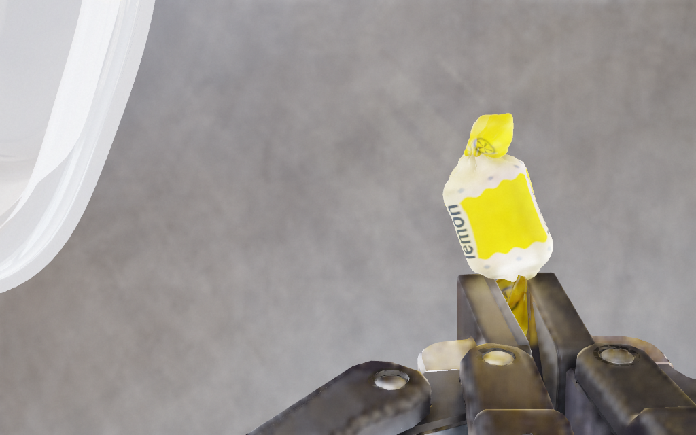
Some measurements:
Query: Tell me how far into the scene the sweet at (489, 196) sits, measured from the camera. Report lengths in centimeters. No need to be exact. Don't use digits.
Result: fifteen centimetres
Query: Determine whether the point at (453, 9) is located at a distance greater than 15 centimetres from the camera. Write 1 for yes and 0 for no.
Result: 1
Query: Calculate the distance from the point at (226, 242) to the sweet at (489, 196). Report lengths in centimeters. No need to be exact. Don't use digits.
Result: twelve centimetres
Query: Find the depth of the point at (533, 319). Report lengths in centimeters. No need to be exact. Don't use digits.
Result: fifteen centimetres
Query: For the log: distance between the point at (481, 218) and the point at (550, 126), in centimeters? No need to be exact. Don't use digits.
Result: nine centimetres
